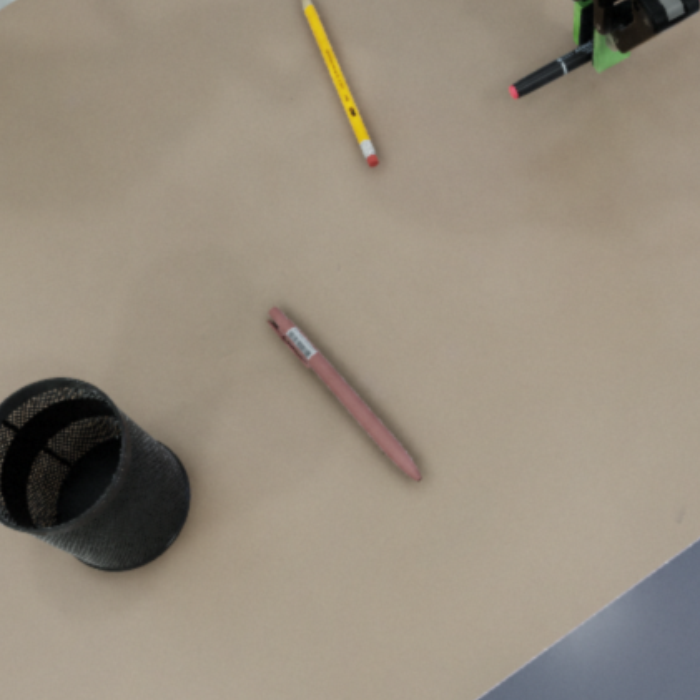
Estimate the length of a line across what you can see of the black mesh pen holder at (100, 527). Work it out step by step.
Actual size ≈ 7.8 cm
Edges: (49, 543), (117, 407)
Apparent size = √((117 − 49)² + (543 − 407)²) = 152 px
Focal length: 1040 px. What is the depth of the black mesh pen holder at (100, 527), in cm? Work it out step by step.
Distance = focal length × actual size ÷ apparent size = 1040 × 7.8 ÷ 152 = 53.4 cm
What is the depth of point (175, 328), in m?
0.65
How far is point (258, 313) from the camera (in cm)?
64.7
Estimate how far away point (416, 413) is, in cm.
60.7
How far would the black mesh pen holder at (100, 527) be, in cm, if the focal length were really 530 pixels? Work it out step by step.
Distance = focal length × actual size ÷ apparent size = 530 × 7.8 ÷ 152 = 27.2 cm
